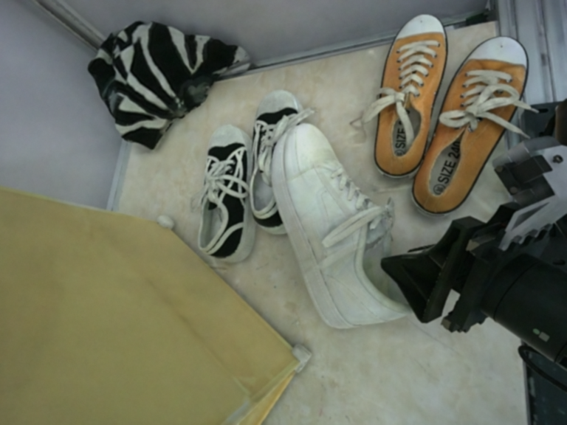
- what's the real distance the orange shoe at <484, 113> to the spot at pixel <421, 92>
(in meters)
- roughly 0.077 m
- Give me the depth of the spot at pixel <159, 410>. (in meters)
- roughly 0.180 m
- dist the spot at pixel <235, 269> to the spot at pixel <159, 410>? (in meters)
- roughly 0.275 m
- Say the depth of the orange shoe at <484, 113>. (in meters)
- roughly 0.304 m
